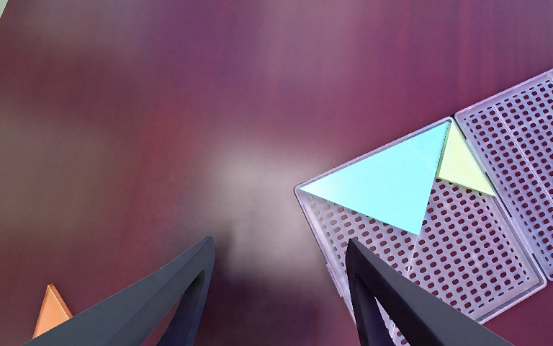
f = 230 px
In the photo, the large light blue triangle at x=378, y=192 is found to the right of the gripper.
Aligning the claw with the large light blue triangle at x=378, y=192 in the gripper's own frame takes 7.4 cm right and 1.1 cm down.
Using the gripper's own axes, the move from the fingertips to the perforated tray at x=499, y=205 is 17.3 cm right, 2.3 cm down and 7.6 cm forward.
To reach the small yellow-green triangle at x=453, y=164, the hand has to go right.
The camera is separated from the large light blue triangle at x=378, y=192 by 17.8 cm.
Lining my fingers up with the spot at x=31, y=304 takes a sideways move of 16.9 cm left.
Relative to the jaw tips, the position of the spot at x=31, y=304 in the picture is lower.
